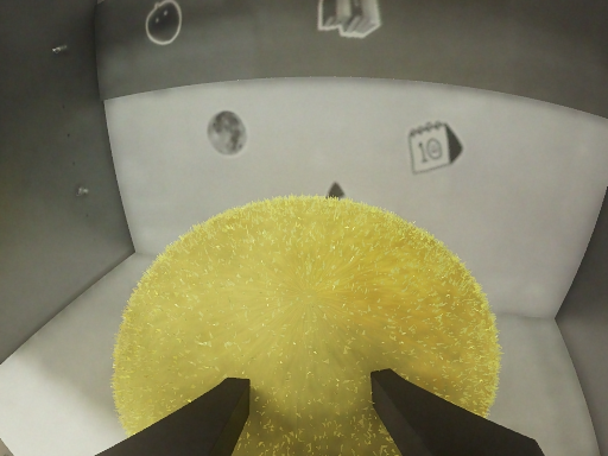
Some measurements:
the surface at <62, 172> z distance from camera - 26.5 centimeters.
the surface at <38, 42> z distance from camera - 19.4 centimeters.
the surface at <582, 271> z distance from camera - 21.6 centimeters.
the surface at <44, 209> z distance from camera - 24.8 centimeters.
